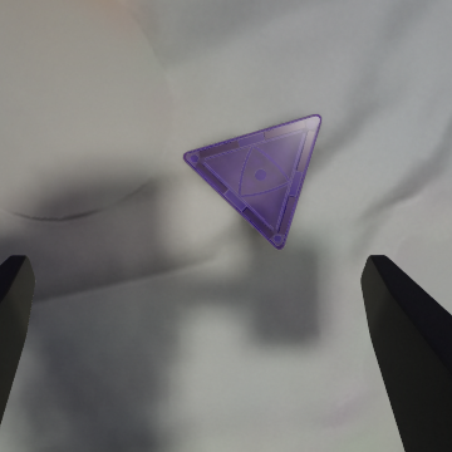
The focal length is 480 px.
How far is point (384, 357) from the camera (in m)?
0.114
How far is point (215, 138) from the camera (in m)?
0.251
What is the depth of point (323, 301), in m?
0.267
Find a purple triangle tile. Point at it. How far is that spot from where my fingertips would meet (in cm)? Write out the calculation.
Where the fingertips would meet: at (198, 268), depth ≈ 12.7 cm
Purple triangle tile: at (278, 152), depth ≈ 24.5 cm
Forward = object depth − fingertip depth = 24.5 − 12.7 = 11.8 cm
Right of the fingertips ≈ 4.2 cm
Down from the fingertips ≈ -4.8 cm
Straight-line distance = √(forward² + right² + down²) = √(11.8² + 4.2² + (-4.8)²) = 13.4 cm
